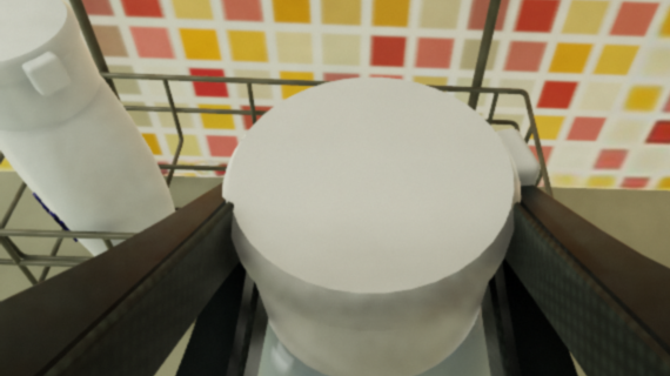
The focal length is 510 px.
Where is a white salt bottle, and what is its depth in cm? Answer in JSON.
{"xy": [101, 180], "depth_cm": 20.3}
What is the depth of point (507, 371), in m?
0.073
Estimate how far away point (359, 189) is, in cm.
7.3
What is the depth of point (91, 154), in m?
0.195
